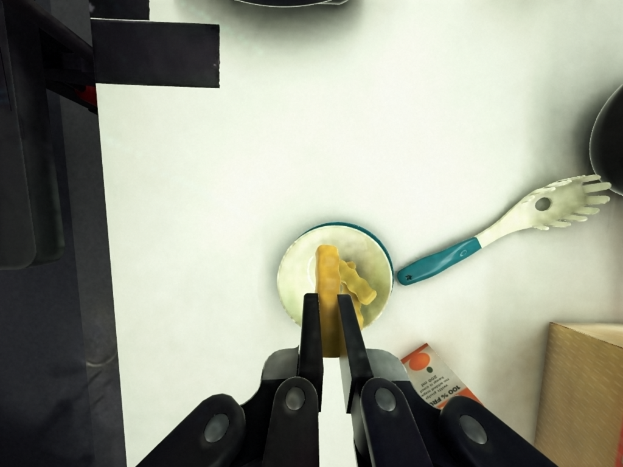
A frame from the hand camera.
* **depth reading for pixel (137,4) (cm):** 15.8
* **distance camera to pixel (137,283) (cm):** 17.9
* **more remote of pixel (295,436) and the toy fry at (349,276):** toy fry at (349,276)
